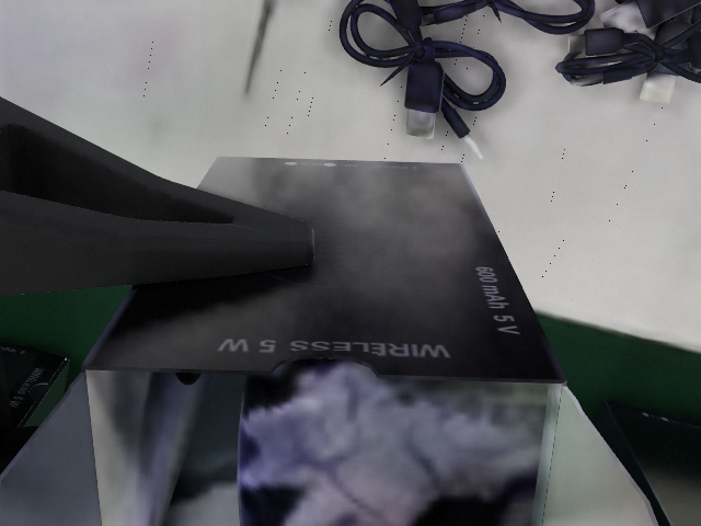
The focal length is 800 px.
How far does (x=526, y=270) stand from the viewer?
0.373 metres

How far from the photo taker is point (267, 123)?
0.348 meters

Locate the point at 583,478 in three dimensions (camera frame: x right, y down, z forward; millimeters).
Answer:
(30, 28, 105)

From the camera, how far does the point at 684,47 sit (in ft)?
1.074

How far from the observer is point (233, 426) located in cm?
19.4

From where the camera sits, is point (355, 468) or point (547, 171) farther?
point (547, 171)

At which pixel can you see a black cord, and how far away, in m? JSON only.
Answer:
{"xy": [420, 87], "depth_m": 0.333}

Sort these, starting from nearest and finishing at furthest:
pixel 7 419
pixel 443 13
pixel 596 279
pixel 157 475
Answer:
pixel 157 475
pixel 7 419
pixel 443 13
pixel 596 279

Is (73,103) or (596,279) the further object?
(596,279)

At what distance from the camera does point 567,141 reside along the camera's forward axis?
35.0 centimetres

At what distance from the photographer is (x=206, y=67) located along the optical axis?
1.114 ft

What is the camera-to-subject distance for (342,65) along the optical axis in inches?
13.34

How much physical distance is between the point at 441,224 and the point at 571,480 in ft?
0.239

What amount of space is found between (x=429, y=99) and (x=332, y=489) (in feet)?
0.777

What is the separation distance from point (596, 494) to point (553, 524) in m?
0.016

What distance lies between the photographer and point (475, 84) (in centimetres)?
34.1

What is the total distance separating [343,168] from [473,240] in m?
0.059

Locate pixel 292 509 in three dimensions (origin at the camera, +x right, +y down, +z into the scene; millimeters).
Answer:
(-9, 38, 125)
